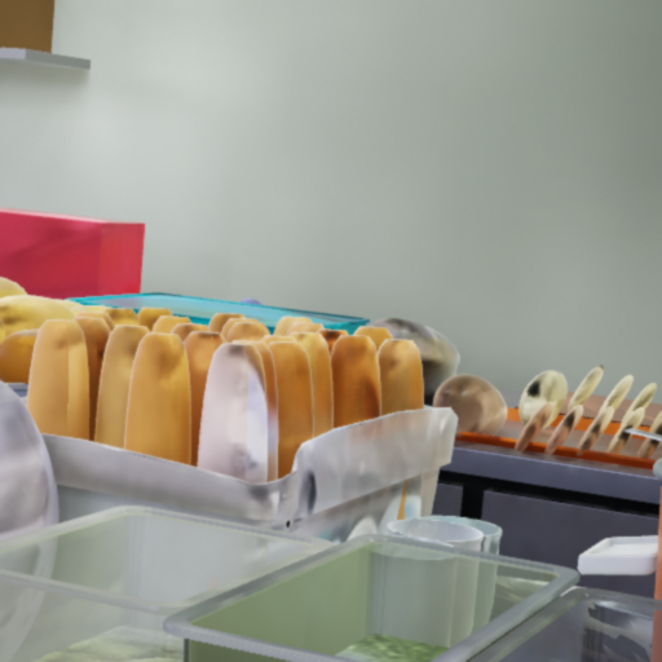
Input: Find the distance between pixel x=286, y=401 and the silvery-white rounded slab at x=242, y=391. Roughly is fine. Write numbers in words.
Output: Nine centimetres.
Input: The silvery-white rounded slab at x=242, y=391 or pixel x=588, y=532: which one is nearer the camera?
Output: The silvery-white rounded slab at x=242, y=391.
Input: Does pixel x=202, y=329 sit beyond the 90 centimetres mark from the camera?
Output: Yep.
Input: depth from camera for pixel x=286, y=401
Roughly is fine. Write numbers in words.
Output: One hundred forty-three centimetres.
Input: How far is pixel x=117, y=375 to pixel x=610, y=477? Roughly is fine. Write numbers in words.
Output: One hundred thirty-three centimetres.
